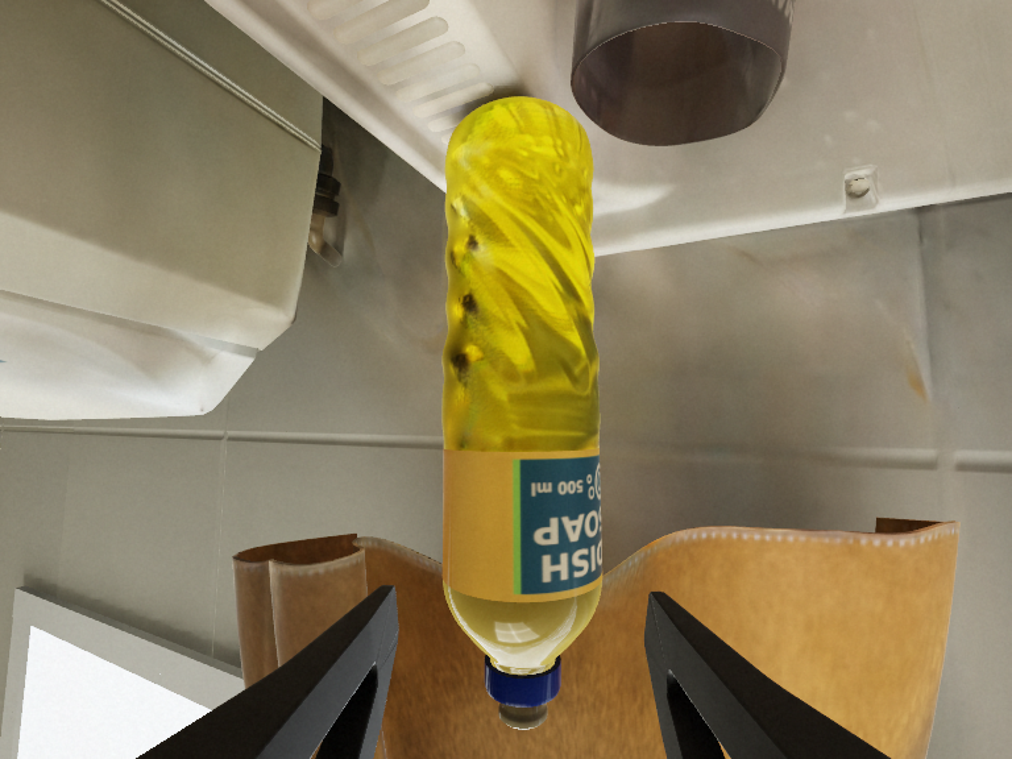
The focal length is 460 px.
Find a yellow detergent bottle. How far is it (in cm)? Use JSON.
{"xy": [505, 146], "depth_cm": 16.7}
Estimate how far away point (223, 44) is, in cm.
24.5
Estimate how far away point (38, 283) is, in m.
0.195
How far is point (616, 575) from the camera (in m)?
0.198
